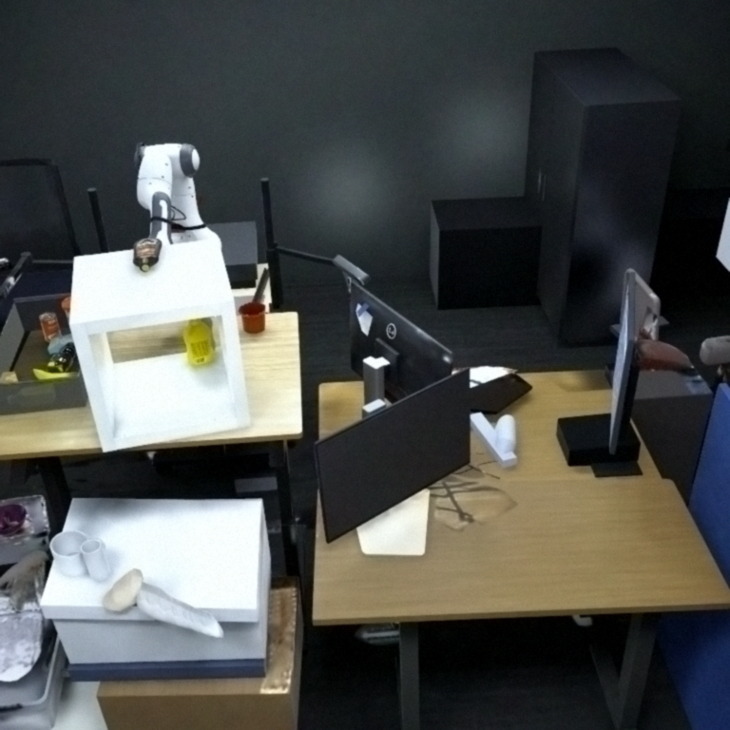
- Estimate how far from the lens the white open shelf box at (194,290) is.
A. 4.34m
B. 2.19m
- B.
- which one is more distant the red cup at (257,322) or the slim white cup at (99,569)
A. the slim white cup
B. the red cup
- B.
- Camera-to-yellow mustard bottle at (199,339) range?
A. 9.73m
B. 2.51m
C. 19.15m
D. 4.94m
- B.
- What is the depth value of the spot at (452,457)?
A. 7.85m
B. 4.38m
C. 2.45m
D. 14.05m
- C.
- Need depth of the spot at (238,606) from the camera.
A. 6.31m
B. 3.47m
C. 1.91m
- C.
- Verify: the spot at (203,693) has smaller depth from the camera than the spot at (651,718).
A. No
B. Yes
- B.
- Distance from the white open shelf box at (194,290) to the spot at (440,387)?
A. 0.43m
B. 0.26m
C. 0.16m
D. 0.71m
- D.
- farther from camera: the spot at (293,553) or the spot at (440,387)?
A. the spot at (293,553)
B. the spot at (440,387)
- A.
